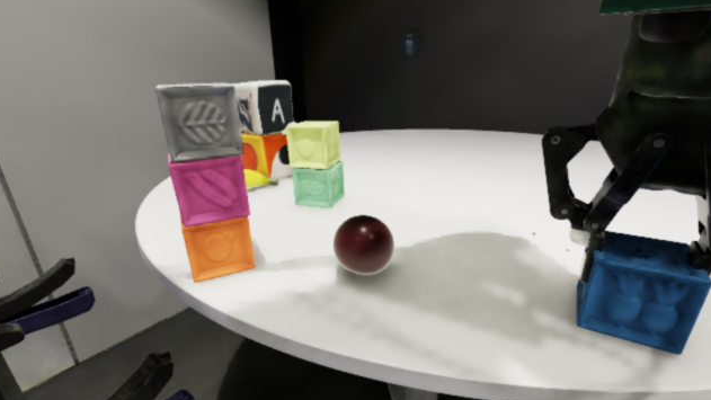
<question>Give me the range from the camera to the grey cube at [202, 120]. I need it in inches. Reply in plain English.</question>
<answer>The grey cube at [202, 120] has a depth from the camera of 10.3 inches.</answer>
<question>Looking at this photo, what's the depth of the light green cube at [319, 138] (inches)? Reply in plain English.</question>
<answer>The distance between the lens and the light green cube at [319, 138] is 17.3 inches.</answer>
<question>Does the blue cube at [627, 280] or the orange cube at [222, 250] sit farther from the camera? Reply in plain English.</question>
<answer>Given the blue cube at [627, 280] and the orange cube at [222, 250], the farther one from the lens is the orange cube.</answer>
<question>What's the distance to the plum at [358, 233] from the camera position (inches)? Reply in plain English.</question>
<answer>In this image, the depth of the plum at [358, 233] is roughly 11.3 inches.</answer>
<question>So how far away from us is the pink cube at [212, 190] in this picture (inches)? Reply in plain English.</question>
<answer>Relative to the camera, the pink cube at [212, 190] sits at a depth of 11.1 inches.</answer>
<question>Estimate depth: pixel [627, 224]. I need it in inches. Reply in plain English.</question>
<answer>The distance between the camera and pixel [627, 224] comes out to 15.9 inches.</answer>
